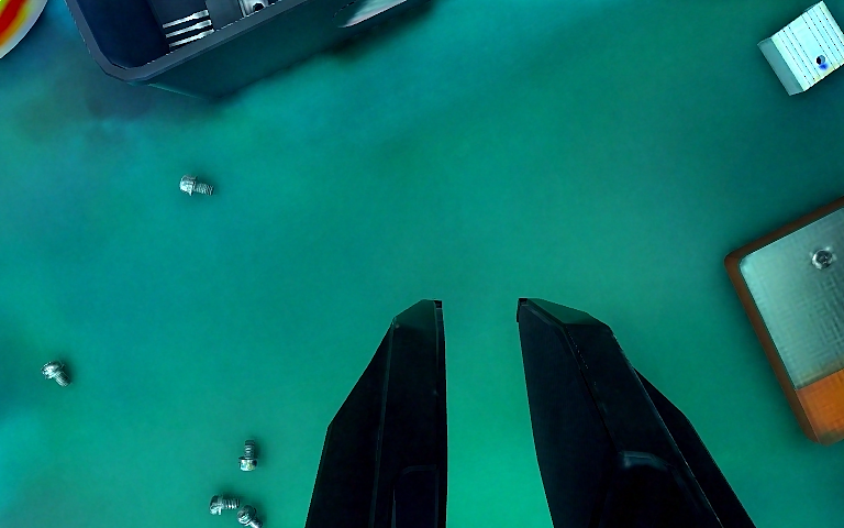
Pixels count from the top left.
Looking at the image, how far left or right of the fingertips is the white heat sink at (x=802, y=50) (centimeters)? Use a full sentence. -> The lateral offset of the white heat sink from the gripper fingertips is 8.4 centimetres right.
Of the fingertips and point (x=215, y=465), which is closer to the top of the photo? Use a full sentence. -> The fingertips are nearer the top of the photo than point (x=215, y=465).
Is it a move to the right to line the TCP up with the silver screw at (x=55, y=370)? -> no
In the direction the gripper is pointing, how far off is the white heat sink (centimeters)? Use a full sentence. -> The white heat sink lies ahead of the gripper tips, along the gripper axis, by 5.0 centimetres.
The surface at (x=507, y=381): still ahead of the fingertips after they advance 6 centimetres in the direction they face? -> no
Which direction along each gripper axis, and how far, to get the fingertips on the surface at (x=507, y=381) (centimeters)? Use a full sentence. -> Measured from the fingertips in the gripper's frame, the surface at (x=507, y=381) lies 1.1 centimetres right, 4.1 centimetres down and 2.4 centimetres forward.
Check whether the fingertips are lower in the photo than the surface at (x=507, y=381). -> No.
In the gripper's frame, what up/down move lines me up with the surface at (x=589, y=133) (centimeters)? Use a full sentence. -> In the gripper's frame, the vertical correction needed to align with the surface at (x=589, y=133) is 2.7 centimetres up.
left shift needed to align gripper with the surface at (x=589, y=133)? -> no
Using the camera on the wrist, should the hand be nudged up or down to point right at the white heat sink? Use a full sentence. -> Seen from the hand camera, aiming at the white heat sink calls for a shift up.
